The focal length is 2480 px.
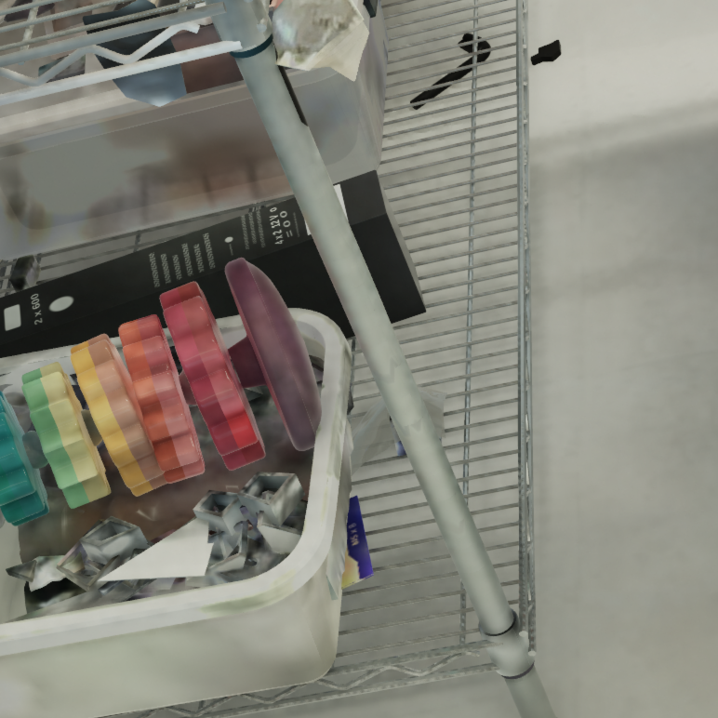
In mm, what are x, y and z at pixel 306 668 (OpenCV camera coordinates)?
(-39, 229, 1840)

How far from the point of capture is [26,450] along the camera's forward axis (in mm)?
1862

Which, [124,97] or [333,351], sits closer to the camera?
[333,351]

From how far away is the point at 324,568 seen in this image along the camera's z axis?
6.030ft

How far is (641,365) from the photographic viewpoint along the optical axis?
2.197m

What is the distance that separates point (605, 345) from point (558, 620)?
12.64 inches

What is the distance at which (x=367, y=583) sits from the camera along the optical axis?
2.110 m

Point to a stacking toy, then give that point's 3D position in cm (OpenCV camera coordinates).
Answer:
(68, 465), at (-21.5, 7.9, 183.5)

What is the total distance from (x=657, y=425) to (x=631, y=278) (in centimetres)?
20.0

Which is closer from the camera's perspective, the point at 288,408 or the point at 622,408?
the point at 288,408

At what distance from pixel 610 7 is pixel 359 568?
915 mm

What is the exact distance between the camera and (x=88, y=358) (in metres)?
1.845

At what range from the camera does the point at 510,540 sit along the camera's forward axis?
82.36 inches

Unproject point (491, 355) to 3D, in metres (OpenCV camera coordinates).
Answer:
(0.111, -0.003, 2.079)

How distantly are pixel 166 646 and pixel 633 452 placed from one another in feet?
1.637

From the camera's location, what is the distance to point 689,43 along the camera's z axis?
252.2 cm

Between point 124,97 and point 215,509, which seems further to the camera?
point 124,97

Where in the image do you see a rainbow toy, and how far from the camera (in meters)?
[297,392], 1.817 meters

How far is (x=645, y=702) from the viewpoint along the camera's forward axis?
6.293 ft
